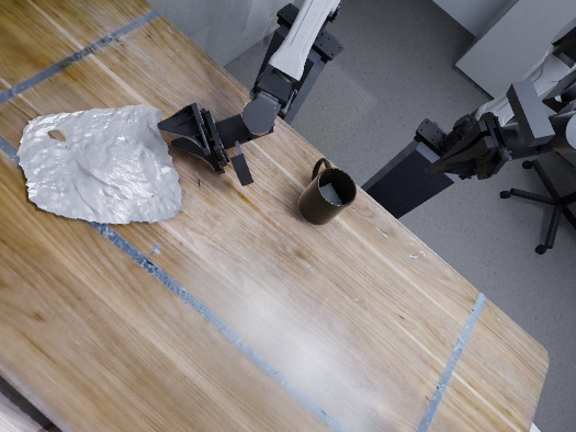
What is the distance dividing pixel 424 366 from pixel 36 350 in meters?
0.72

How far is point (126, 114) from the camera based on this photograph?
805 mm

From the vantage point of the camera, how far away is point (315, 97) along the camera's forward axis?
217.8 cm

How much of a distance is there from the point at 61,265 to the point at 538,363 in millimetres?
1038

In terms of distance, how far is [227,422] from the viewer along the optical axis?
65.0 centimetres

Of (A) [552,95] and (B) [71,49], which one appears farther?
(B) [71,49]

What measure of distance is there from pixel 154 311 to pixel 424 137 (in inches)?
32.07

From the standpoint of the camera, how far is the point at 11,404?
0.58m

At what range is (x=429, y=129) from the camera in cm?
108.6

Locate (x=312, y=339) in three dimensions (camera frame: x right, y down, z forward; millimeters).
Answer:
(46, 240, 757)

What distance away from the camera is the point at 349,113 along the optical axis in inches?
87.33

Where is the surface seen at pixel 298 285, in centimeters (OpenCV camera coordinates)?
(2.1, 14.2, 79.1)

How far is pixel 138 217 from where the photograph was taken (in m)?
0.73

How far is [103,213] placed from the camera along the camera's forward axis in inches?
27.67

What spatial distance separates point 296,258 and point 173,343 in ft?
0.96

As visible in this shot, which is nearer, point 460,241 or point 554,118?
point 554,118

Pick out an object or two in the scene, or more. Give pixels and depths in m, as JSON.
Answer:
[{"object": "dark mug", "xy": [313, 203], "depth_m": 0.795}, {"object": "crumpled sheet", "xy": [94, 166], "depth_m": 0.719}]
